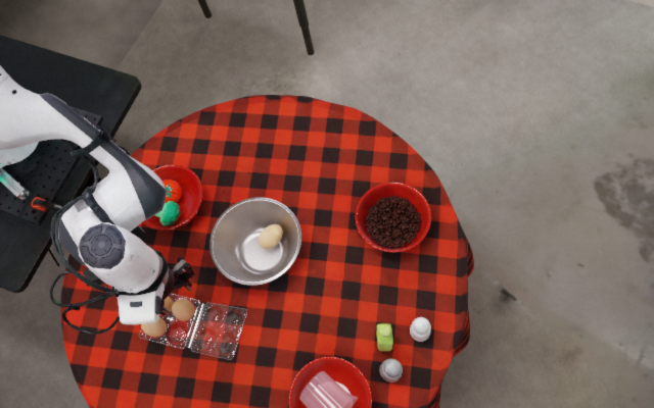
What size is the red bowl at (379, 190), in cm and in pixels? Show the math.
Physical span ≈ 16.2 cm
Opposite edges: (355, 217), (430, 217)
Span in pixels = 430 - 355 = 75 px
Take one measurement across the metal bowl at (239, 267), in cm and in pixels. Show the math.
Physical span ≈ 20.0 cm
Opposite edges: (222, 274), (289, 208)
Span in pixels = √((289 - 222)² + (274 - 208)²) = 94 px
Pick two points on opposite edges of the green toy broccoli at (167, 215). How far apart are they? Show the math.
Physical span ≈ 5.7 cm
Opposite edges: (161, 223), (177, 204)
Span in pixels = √((177 - 161)² + (223 - 204)²) = 25 px
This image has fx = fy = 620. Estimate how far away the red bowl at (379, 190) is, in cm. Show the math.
Distance from the camera = focal length · physical span / span in pixels = 620 · 16.2 / 75 = 133.9 cm
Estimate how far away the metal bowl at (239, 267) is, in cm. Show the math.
Distance from the camera = focal length · physical span / span in pixels = 620 · 20.0 / 94 = 131.9 cm
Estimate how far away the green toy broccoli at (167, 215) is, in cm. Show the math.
Distance from the camera = focal length · physical span / span in pixels = 620 · 5.7 / 25 = 141.4 cm
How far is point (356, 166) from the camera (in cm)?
145.1
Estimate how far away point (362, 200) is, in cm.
135.6
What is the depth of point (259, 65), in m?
2.491
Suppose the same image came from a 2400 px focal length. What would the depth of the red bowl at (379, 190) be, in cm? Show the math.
Distance from the camera = focal length · physical span / span in pixels = 2400 · 16.2 / 75 = 518.4 cm
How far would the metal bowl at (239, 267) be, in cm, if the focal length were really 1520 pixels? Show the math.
Distance from the camera = focal length · physical span / span in pixels = 1520 · 20.0 / 94 = 323.4 cm
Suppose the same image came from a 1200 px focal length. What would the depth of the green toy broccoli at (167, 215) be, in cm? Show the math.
Distance from the camera = focal length · physical span / span in pixels = 1200 · 5.7 / 25 = 273.6 cm
